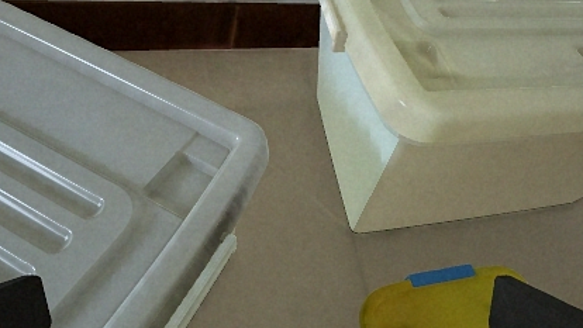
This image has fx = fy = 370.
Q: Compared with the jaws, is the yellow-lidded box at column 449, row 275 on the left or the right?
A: Right.
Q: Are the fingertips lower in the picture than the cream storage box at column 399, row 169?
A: Yes.
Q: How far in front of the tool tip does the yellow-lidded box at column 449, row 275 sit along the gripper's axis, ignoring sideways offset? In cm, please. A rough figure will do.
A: 31cm.
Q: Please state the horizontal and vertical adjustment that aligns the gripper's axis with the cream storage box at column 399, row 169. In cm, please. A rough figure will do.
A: Right 10cm, then down 11cm.
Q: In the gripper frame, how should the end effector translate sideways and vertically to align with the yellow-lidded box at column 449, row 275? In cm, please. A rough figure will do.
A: Right 16cm, then down 24cm.
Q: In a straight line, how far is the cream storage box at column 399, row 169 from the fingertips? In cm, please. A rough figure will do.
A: 36cm.
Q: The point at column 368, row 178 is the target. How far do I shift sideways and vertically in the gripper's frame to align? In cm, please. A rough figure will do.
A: Right 7cm, then down 14cm.
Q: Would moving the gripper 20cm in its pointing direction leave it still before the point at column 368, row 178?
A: Yes.
